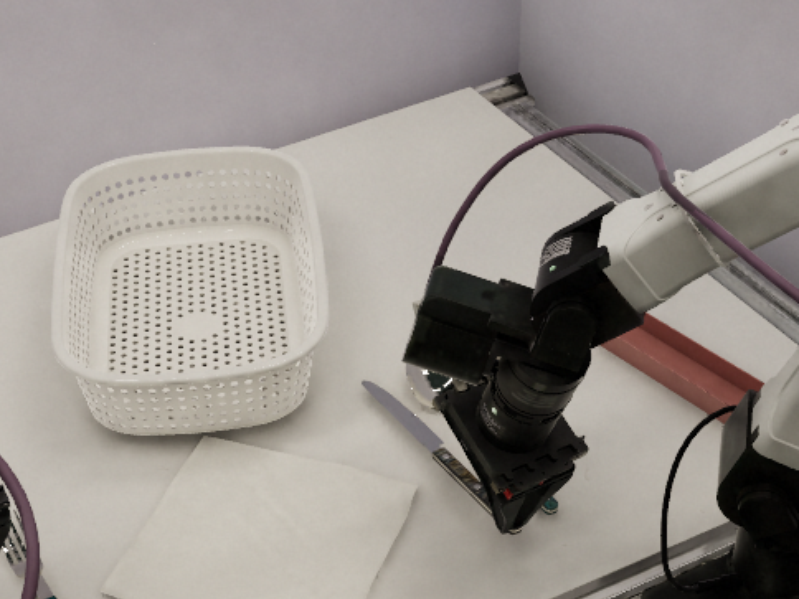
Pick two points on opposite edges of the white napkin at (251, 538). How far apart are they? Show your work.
Actual span ≈ 19.7 cm
Opposite edges: (153, 513), (376, 572)
Span in the image = √((376 − 153)² + (572 − 513)²) = 231 px
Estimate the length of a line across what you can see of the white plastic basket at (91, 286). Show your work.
Actual span ≈ 24.5 cm
Opposite edges: (52, 297), (326, 284)
Span in the image = √((326 − 52)² + (297 − 284)²) = 274 px
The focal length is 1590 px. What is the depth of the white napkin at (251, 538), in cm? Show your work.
Distance = focal length × actual span ÷ span in the image = 1590 × 19.7 ÷ 231 = 135.6 cm
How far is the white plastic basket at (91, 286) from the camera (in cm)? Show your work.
Distance = focal length × actual span ÷ span in the image = 1590 × 24.5 ÷ 274 = 142.2 cm
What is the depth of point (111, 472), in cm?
137.6
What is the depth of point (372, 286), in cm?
155.2
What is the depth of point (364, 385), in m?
1.42
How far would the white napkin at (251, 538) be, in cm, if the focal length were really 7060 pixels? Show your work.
Distance = focal length × actual span ÷ span in the image = 7060 × 19.7 ÷ 231 = 602.1 cm
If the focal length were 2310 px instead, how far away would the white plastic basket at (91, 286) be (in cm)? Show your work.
Distance = focal length × actual span ÷ span in the image = 2310 × 24.5 ÷ 274 = 206.6 cm
